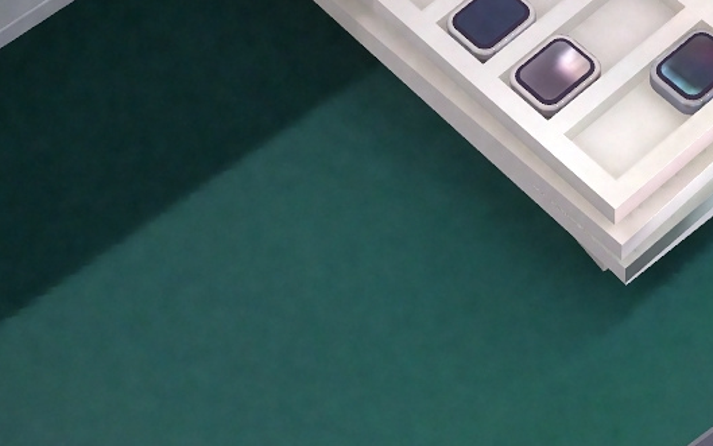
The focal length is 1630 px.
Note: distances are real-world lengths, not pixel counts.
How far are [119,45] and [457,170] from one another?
273 millimetres

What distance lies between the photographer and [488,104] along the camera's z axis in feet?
3.30

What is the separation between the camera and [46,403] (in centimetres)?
105.3

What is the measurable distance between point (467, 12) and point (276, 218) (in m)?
0.19

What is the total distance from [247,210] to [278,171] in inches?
1.40

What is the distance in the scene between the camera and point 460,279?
1.05 m

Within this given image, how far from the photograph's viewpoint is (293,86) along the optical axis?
114.3 cm

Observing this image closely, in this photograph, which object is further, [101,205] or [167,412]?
[101,205]

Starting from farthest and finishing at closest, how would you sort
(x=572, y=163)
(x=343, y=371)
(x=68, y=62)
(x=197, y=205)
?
(x=68, y=62), (x=197, y=205), (x=343, y=371), (x=572, y=163)

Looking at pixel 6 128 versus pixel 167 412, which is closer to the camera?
pixel 167 412

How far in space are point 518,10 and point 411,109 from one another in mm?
129

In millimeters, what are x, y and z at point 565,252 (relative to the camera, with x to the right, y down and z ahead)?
(135, 19, 1054)

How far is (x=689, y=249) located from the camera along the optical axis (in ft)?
3.42

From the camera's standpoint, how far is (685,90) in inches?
38.54

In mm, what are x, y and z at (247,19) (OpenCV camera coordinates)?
(-79, -147, 1176)

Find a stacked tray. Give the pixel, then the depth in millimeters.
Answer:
(685, 217), 987 millimeters

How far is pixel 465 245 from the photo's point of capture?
1066 mm

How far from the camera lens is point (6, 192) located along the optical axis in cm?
113.4
